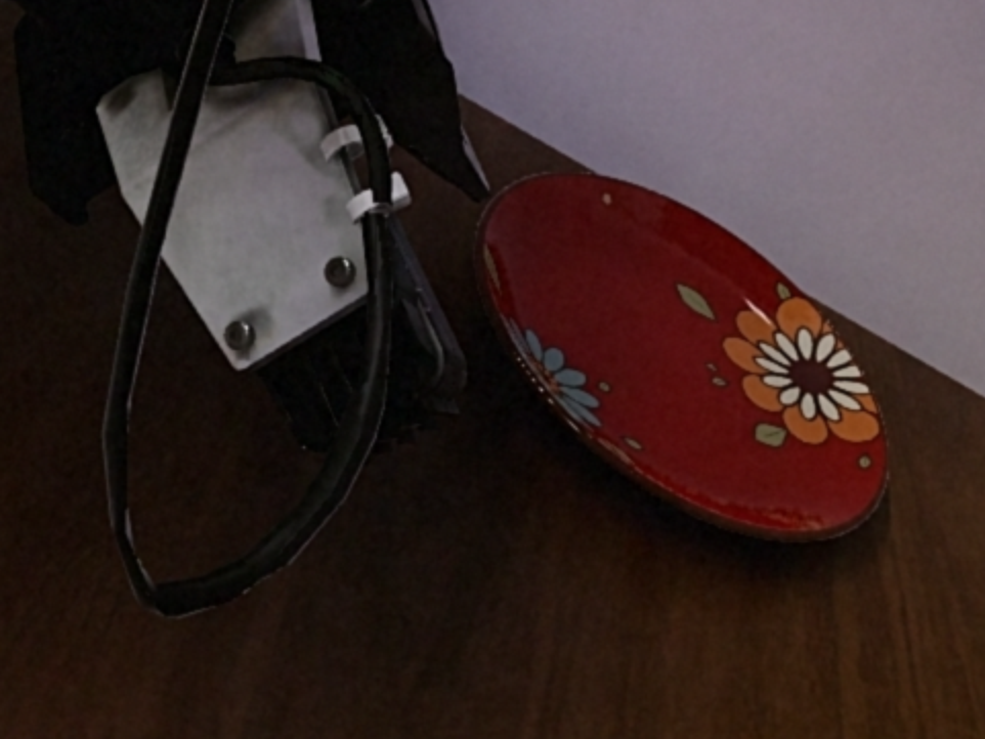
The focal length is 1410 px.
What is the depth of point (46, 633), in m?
0.303
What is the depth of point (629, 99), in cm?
61.0
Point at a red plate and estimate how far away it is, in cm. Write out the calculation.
Location: (607, 267)
Edge pixels: (489, 203), (874, 511)
Apparent size = sqrt((874 - 489)^2 + (511 - 203)^2) = 493 px
True size: about 15.9 cm
Distance from the camera = focal length * true size / apparent size = 1410 * 15.9 / 493 = 45.5 cm
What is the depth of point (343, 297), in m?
0.263
